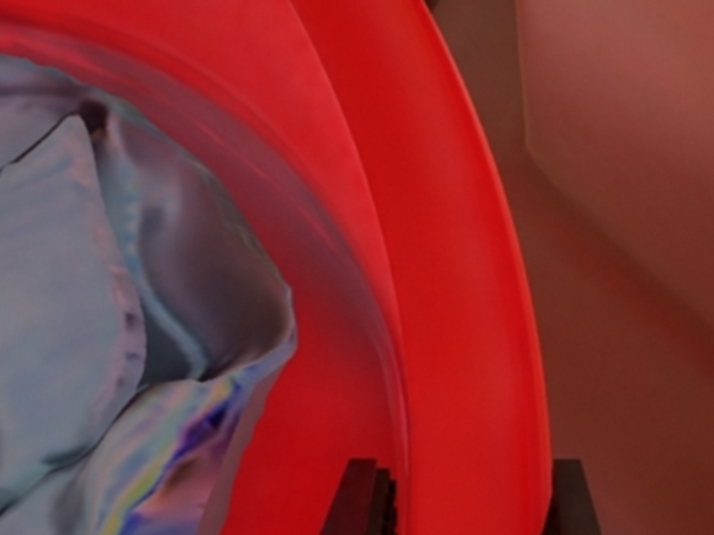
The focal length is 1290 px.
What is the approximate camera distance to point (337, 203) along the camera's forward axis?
31.7 centimetres

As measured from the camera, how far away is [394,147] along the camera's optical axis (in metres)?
0.194

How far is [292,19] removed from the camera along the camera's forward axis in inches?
8.73

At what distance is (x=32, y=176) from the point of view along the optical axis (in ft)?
1.119

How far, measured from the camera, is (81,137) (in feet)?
1.134

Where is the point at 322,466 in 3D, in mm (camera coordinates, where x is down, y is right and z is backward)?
(52, -9, -336)

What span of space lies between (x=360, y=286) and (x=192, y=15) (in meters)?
0.079

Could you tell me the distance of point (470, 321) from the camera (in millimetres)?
186

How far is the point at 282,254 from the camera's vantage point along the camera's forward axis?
364mm

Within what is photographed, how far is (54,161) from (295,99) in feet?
0.266

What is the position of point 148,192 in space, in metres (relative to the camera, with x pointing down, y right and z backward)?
(-0.020, -0.054, -0.345)

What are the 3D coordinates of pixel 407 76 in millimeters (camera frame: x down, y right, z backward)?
(-29, 8, -197)

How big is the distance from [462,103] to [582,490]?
61mm

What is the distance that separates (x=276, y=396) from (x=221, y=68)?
0.090 meters

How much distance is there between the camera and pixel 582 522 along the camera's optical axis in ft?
0.590

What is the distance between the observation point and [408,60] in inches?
7.77

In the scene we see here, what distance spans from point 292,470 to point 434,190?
16.5 cm

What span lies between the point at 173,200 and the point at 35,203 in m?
0.034
